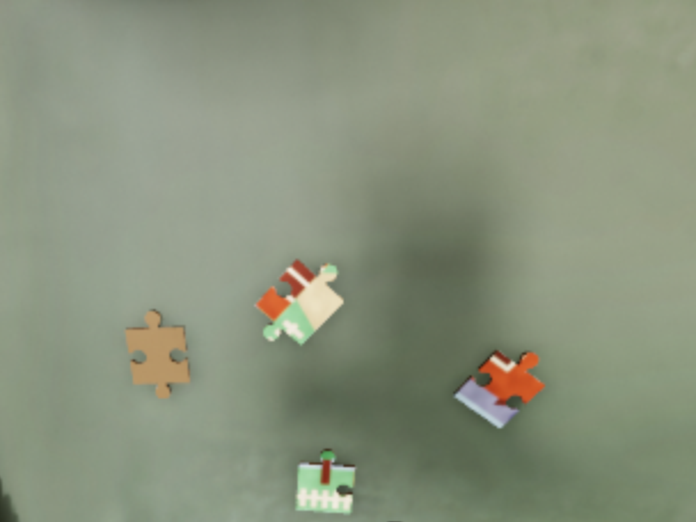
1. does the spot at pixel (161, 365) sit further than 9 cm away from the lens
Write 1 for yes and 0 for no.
1
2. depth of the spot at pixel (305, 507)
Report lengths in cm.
23.7 cm.
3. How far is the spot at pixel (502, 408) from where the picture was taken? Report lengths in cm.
23.9 cm.
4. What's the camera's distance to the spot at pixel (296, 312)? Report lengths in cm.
21.7 cm.
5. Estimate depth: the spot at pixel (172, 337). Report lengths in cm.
21.1 cm.
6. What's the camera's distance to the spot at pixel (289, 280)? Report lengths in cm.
21.4 cm.
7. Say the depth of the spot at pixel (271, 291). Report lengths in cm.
21.3 cm.
